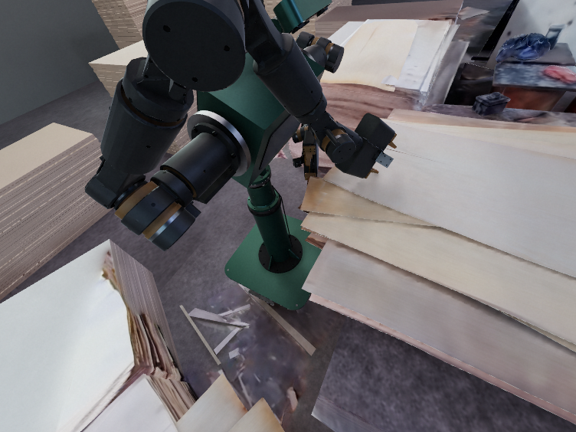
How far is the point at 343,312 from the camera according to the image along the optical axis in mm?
461

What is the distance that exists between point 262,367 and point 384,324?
101.2 centimetres

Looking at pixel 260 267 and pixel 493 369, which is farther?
pixel 260 267

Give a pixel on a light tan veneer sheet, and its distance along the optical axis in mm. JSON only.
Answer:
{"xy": [340, 202], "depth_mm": 642}

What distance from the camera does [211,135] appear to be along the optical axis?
496mm

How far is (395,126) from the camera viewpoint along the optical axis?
86.2cm

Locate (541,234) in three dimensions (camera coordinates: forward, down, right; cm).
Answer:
(49.8, 3.7, 52.6)

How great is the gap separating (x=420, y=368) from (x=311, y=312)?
0.911 metres

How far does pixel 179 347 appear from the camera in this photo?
1338mm

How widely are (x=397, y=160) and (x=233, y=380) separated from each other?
1.246 meters

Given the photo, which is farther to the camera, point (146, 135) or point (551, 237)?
point (551, 237)

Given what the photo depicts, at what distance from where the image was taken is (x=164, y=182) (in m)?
0.430

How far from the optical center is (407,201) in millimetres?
607

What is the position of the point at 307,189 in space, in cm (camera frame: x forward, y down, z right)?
(68.2, -7.8, 5.6)

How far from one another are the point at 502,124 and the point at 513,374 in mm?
839

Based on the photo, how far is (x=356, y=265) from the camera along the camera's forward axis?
533 mm

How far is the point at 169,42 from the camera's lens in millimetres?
151

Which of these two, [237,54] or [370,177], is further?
[370,177]
